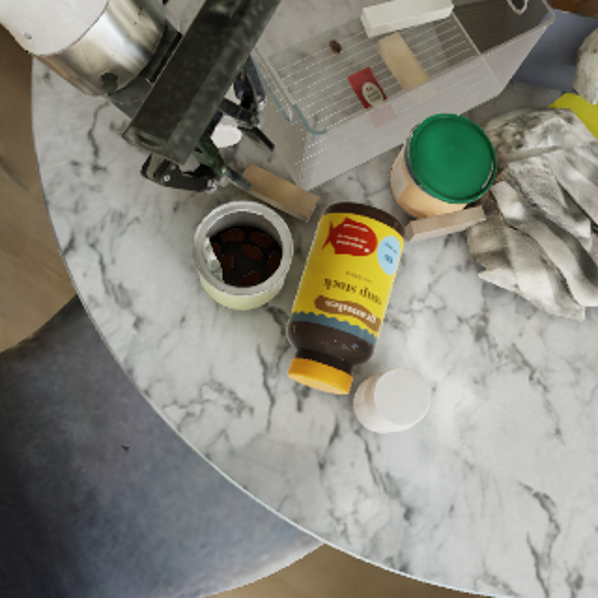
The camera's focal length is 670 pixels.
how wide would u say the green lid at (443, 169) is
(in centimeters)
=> I'd say 8.7 centimeters.
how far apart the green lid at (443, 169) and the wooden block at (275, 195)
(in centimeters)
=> It's about 16.0 centimeters.
